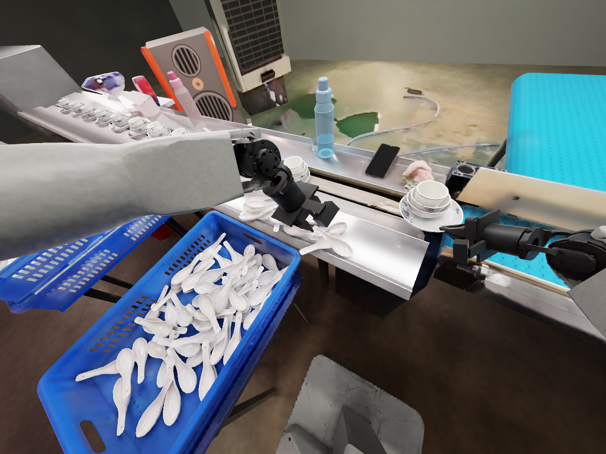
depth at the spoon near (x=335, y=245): 53.1 centimeters
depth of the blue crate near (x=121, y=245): 74.3 centimeters
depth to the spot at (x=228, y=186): 26.7 centimeters
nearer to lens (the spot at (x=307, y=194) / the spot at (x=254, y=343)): The spot at (x=307, y=194)
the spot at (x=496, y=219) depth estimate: 40.2 centimeters
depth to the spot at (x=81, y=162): 18.4 centimeters
